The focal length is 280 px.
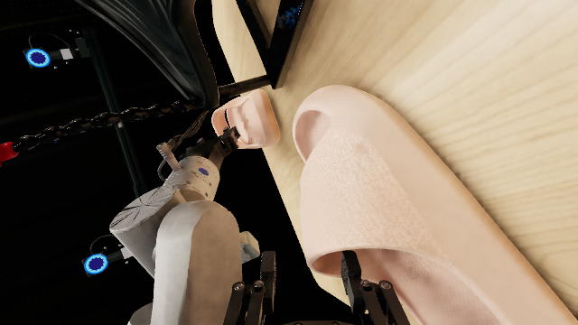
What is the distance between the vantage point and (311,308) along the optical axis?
145.0cm

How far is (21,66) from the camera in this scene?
49.72 inches

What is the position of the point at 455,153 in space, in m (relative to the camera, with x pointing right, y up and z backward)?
(0.088, 0.005, -0.150)

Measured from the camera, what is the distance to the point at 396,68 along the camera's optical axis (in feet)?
0.555

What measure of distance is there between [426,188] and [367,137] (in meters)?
0.043

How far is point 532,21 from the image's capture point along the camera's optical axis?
101 mm

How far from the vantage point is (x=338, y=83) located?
235 millimetres

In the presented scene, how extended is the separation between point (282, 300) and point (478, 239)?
1475 mm

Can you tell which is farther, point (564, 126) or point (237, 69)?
point (237, 69)

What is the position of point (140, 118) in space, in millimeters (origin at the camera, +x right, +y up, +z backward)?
(-162, 48, -309)

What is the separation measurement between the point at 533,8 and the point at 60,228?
1.552m

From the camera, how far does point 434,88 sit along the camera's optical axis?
5.85 inches

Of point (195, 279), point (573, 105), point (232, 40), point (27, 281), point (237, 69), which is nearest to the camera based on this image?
point (573, 105)

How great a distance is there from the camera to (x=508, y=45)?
0.110 meters

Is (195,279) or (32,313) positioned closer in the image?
(195,279)

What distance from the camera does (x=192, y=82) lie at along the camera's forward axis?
31.6cm

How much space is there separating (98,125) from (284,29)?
212 mm
